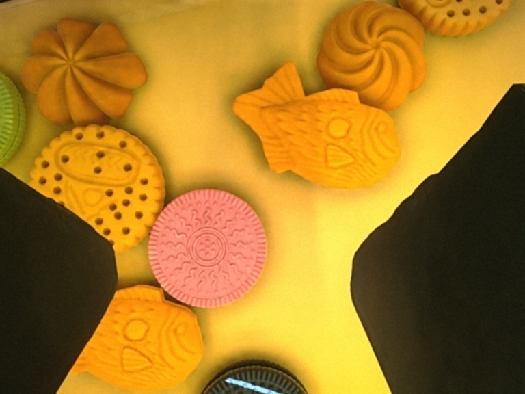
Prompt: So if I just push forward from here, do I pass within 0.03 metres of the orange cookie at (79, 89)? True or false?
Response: false

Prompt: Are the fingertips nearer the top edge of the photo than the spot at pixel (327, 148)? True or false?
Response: False.

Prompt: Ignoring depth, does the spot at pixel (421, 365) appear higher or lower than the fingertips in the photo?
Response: In the photo, the spot at pixel (421, 365) appears lower than the fingertips.

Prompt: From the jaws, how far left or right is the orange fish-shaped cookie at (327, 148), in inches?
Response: Around 1.2 inches to the right.

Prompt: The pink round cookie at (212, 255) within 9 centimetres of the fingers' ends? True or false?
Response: true

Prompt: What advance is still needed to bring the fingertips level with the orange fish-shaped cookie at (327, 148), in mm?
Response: The orange fish-shaped cookie at (327, 148) is 66 millimetres ahead.

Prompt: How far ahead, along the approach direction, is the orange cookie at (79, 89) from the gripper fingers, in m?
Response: Something like 0.075 metres.

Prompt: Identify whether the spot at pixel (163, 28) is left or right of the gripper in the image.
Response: Looks like left.

